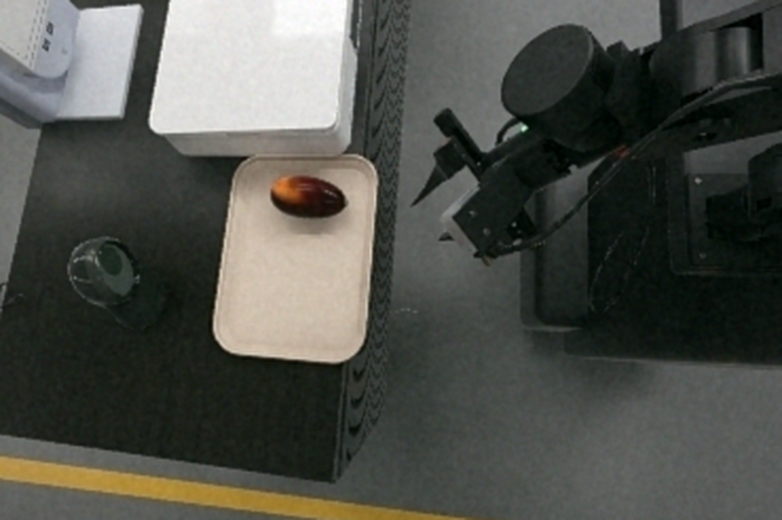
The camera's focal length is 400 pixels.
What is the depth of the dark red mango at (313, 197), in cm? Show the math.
Physical size ≈ 11.8 cm
Edge pixels: (270, 197), (346, 197)
Size in pixels = 346 - 270 = 76 px
Depth = focal length × physical size / size in pixels = 400 × 11.8 / 76 = 62.1 cm
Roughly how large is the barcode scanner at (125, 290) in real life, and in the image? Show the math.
Physical size ≈ 17.0 cm
Edge pixels: (78, 247), (156, 319)
Size in pixels = √((156 - 78)² + (319 - 247)²) = 106 px
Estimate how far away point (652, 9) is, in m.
1.547
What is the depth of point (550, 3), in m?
1.623
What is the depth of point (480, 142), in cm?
157.3
